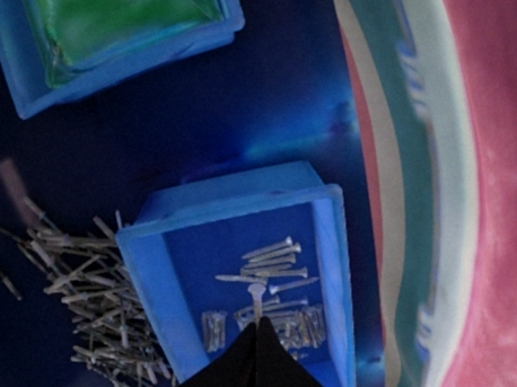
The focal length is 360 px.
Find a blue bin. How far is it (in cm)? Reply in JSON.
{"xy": [169, 227], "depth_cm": 13.8}
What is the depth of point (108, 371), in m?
0.23
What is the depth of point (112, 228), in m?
0.19
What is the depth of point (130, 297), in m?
0.20
